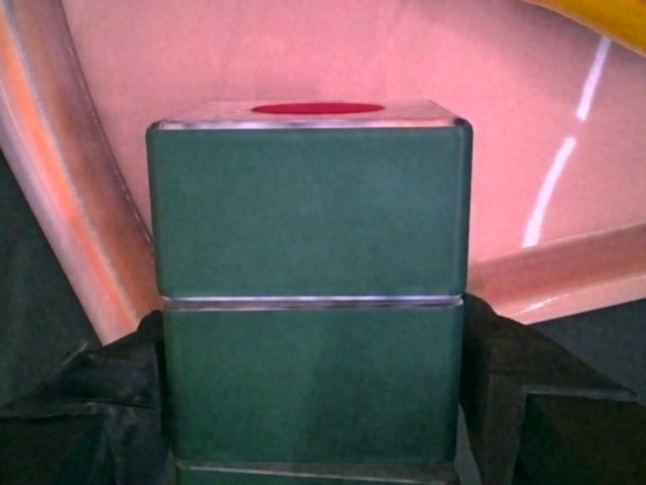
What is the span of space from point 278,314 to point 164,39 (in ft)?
0.30

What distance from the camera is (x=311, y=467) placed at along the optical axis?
0.304ft

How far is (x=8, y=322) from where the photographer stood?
6.89 inches

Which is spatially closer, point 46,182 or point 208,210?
point 208,210

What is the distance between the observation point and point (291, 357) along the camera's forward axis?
0.09m

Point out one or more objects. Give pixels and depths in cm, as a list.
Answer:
- dark green block (361,178): 8.1 cm

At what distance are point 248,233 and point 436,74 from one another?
87 millimetres

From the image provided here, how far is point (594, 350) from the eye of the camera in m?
0.18

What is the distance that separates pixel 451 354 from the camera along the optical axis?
0.09m

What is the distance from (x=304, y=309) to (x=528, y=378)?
0.03 metres

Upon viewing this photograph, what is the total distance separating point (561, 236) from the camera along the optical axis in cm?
16.6

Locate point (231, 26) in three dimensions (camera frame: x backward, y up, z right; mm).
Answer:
(-152, 46, -19)

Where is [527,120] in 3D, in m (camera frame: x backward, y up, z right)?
(-0.158, 0.027, 0.045)

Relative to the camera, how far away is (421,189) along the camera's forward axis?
8.1 centimetres

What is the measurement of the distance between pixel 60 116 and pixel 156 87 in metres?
0.02

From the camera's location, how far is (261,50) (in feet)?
0.50

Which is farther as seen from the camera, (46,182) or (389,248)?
(46,182)
